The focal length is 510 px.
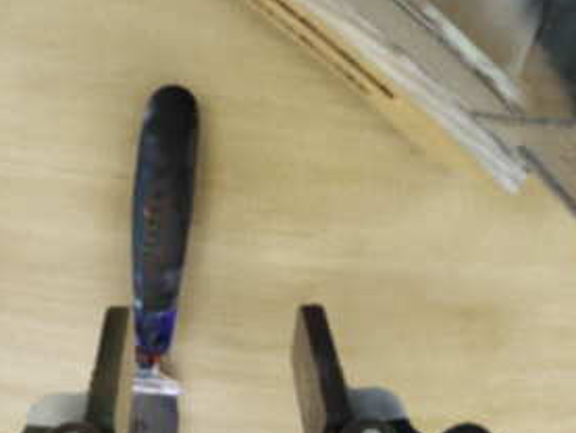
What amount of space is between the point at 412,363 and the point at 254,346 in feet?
0.264

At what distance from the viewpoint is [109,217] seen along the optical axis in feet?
0.661

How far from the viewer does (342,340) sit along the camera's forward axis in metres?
0.234

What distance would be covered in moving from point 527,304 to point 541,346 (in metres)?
0.033

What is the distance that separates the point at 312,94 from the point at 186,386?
0.473 feet

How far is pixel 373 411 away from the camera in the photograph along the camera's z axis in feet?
0.343

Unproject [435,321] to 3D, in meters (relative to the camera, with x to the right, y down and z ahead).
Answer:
(0.073, 0.051, 0.240)

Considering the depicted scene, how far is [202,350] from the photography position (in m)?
0.225

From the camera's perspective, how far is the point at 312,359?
113 mm

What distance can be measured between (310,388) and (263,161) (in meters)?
0.111

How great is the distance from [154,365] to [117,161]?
8.6 centimetres

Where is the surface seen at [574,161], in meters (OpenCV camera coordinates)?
(0.072, -0.012, 0.113)

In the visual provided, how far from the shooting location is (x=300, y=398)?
0.125 meters

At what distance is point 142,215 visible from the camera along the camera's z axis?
178 mm

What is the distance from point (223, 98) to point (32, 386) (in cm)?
16.6

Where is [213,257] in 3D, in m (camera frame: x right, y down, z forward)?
(-0.031, 0.017, 0.213)

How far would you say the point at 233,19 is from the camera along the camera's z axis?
0.187 meters

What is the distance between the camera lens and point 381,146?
21.1 centimetres
